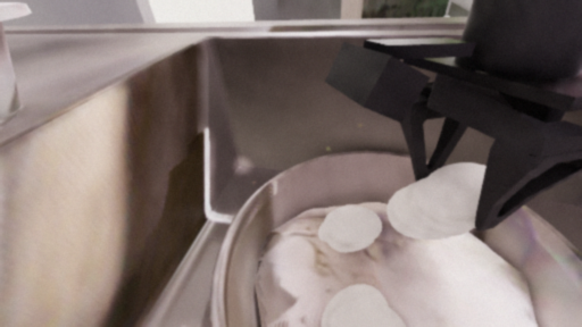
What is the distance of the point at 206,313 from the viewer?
27.2cm

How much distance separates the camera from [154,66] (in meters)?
0.253

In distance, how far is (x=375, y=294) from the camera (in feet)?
0.810

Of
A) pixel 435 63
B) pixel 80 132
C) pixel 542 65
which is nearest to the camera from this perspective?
pixel 542 65

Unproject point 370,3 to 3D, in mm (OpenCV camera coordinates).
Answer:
(291, -588, 953)

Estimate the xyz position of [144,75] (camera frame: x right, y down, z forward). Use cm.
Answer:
(-13.7, -8.3, 24.3)

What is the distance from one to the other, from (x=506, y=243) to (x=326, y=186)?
0.699 feet

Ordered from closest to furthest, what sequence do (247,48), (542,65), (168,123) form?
(542,65) < (168,123) < (247,48)

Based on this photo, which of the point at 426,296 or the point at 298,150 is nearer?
the point at 426,296

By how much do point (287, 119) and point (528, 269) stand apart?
323 mm

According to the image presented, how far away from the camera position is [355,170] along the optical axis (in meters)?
0.372

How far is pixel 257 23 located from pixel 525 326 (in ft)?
1.435

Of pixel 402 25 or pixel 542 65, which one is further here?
pixel 402 25

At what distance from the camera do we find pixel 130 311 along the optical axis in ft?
0.839

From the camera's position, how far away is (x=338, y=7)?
0.657 metres

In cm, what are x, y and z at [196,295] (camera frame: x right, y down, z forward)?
(-10.6, 14.7, 28.8)

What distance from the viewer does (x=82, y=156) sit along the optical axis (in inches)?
7.65

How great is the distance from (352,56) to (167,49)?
0.826 feet

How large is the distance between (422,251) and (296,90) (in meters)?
0.246

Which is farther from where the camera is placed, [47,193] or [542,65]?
[47,193]

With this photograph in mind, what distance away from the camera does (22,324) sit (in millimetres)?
168

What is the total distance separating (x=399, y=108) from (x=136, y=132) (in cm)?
22.9

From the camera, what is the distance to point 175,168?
0.299 m
